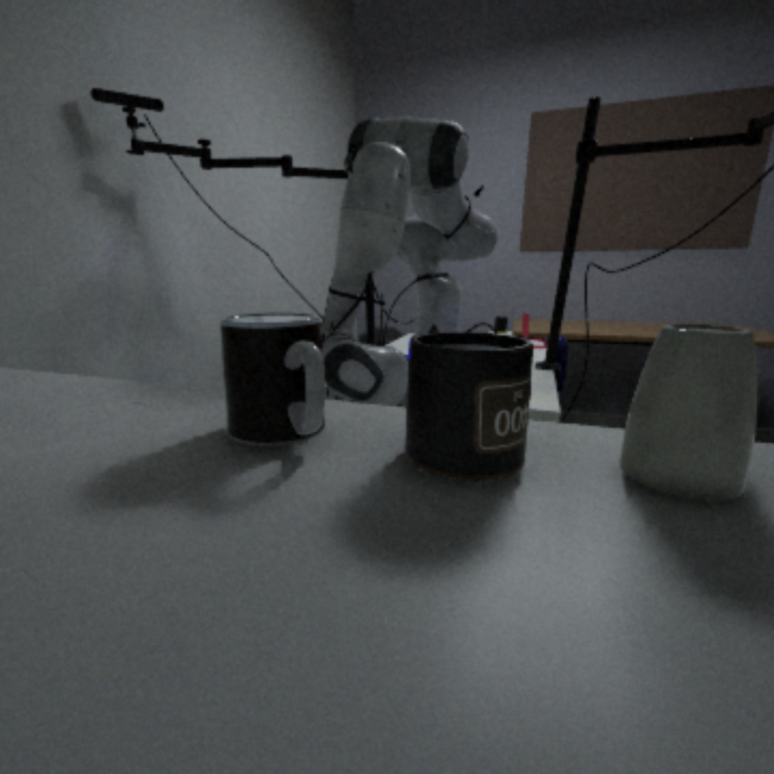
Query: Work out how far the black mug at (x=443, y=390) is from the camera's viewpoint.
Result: 29.0 cm.
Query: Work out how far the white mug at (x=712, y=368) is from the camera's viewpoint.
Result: 26.0 cm.
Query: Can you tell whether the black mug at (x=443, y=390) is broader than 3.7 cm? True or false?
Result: True.
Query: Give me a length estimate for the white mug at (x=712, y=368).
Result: 11.4 cm.
